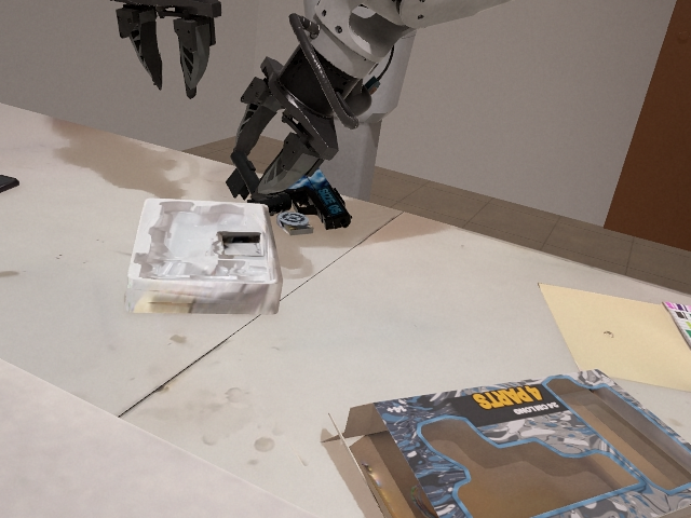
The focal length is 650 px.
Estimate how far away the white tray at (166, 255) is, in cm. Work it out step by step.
Physical size: about 15.5 cm
Edges: (131, 255), (278, 258)
Apparent size = sqrt((278 - 131)^2 + (258 - 255)^2) = 147 px
Depth = focal length * physical size / apparent size = 650 * 15.5 / 147 = 68.5 cm
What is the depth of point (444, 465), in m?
0.454
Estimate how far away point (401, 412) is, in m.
0.501
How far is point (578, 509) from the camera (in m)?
0.438
